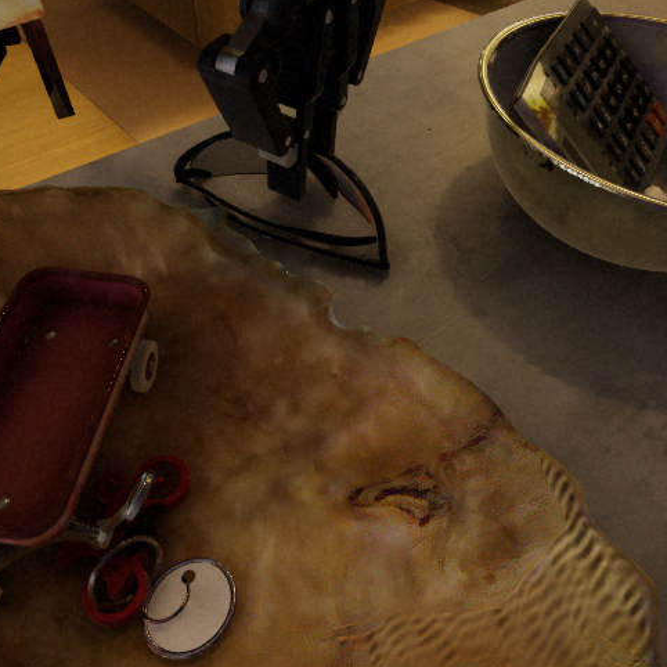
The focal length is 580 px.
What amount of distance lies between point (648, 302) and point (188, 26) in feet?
5.912

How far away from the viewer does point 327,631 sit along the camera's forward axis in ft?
0.607

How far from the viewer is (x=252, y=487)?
0.710ft

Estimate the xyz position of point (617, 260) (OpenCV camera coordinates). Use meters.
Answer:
(0.142, -0.037, 0.290)

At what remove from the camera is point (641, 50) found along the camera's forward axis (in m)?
0.359

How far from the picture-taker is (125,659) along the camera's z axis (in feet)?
0.601

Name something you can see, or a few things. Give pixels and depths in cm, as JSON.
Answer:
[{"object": "red toy wagon", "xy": [64, 374], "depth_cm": 21.2}, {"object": "small white round tag", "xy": [173, 630], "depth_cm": 18.7}]

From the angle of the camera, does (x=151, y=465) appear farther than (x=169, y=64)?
No

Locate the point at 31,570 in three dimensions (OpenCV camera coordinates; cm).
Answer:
(-10.1, 7.9, 19.8)

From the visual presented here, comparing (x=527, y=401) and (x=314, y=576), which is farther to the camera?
(x=527, y=401)

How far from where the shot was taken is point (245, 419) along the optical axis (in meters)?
0.232

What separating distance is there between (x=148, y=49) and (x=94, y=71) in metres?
0.216

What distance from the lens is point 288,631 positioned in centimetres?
18.6

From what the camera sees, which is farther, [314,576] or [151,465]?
[151,465]

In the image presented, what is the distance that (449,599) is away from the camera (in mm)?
185

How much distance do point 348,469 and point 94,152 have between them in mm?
1594

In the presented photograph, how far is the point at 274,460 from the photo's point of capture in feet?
0.720

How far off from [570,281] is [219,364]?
19.3 cm
